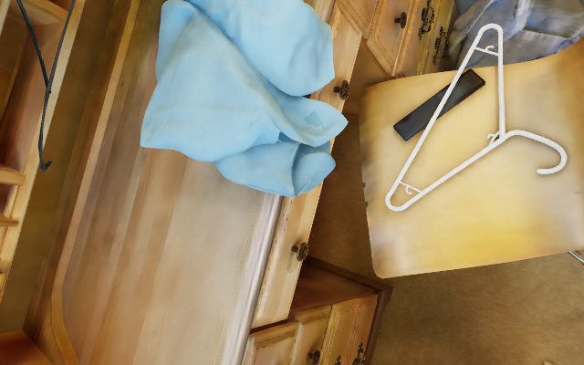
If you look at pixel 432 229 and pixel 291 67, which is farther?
pixel 432 229

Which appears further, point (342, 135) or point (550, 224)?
point (342, 135)

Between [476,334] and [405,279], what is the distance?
0.781 ft

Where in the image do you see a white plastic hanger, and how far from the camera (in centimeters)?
(512, 132), 65.9 centimeters

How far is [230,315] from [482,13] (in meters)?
0.959

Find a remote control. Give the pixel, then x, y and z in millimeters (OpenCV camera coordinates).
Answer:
(426, 109), at (277, -150, 744)

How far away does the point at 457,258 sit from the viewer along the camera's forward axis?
2.214 ft

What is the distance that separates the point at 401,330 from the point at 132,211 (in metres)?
0.886

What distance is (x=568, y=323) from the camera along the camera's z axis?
921 millimetres

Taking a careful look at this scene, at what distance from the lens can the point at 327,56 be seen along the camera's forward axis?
1.636ft

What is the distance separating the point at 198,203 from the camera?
1.910 ft

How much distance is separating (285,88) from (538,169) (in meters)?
0.476

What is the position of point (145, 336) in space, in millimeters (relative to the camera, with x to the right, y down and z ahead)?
(-243, 255, 598)

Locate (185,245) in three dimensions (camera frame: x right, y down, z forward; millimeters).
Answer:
(-172, 101, 582)

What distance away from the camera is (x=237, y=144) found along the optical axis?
45.2cm

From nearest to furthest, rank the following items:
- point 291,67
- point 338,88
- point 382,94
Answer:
point 291,67, point 338,88, point 382,94

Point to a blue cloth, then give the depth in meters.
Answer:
(216,67), 0.456 meters

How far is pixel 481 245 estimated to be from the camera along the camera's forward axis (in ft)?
2.176

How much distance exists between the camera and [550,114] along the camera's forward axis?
649 mm

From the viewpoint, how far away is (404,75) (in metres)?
0.856
